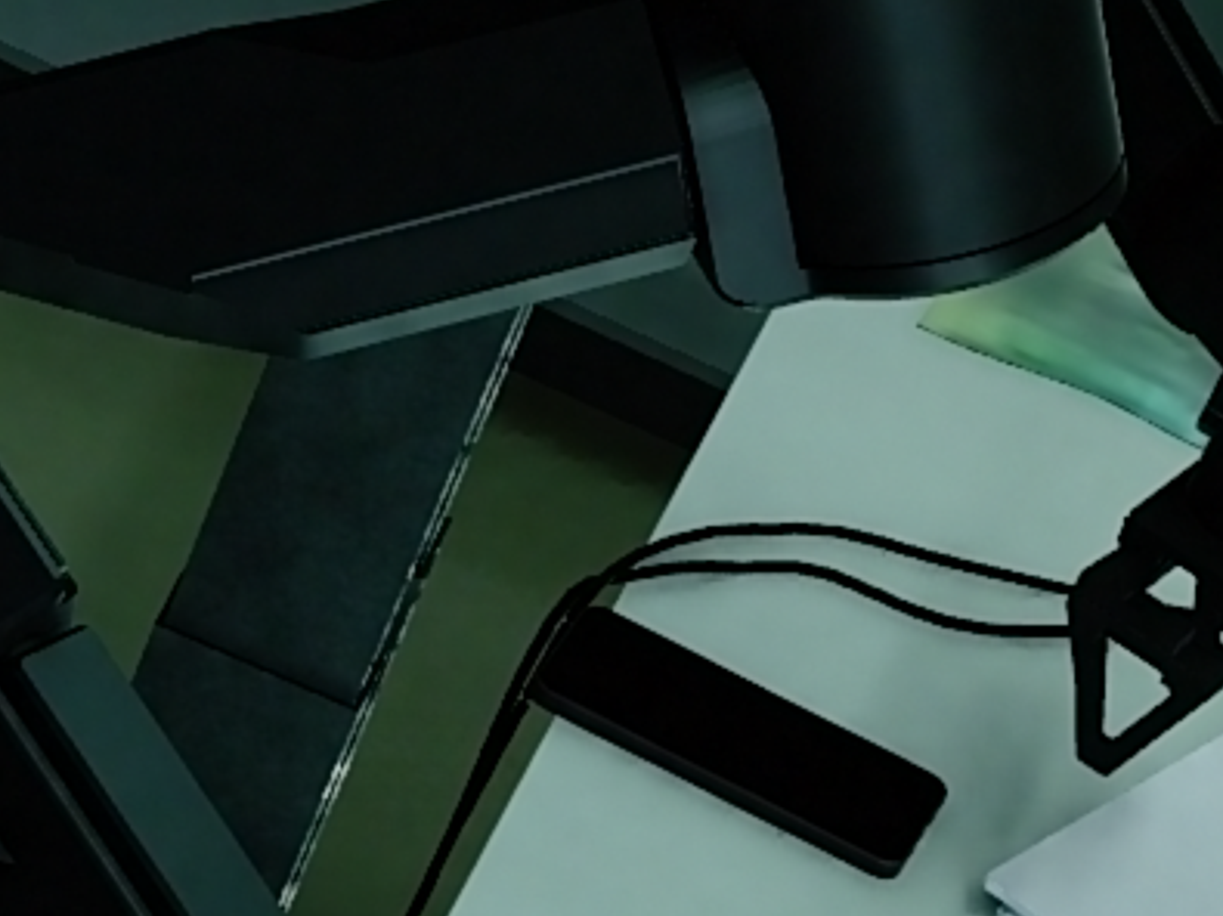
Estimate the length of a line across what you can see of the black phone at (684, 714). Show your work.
True size: about 15.9 cm
Edges: (554, 648), (922, 835)
Size in pixels = sqrt((922 - 554)^2 + (835 - 648)^2) = 413 px
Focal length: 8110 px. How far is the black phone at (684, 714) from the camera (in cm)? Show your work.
Distance from the camera = focal length * true size / size in pixels = 8110 * 15.9 / 413 = 312.2 cm
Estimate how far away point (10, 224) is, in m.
2.36
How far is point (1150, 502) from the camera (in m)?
3.05
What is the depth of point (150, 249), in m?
2.36
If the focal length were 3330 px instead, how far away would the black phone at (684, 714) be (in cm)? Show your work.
Distance from the camera = focal length * true size / size in pixels = 3330 * 15.9 / 413 = 128.2 cm
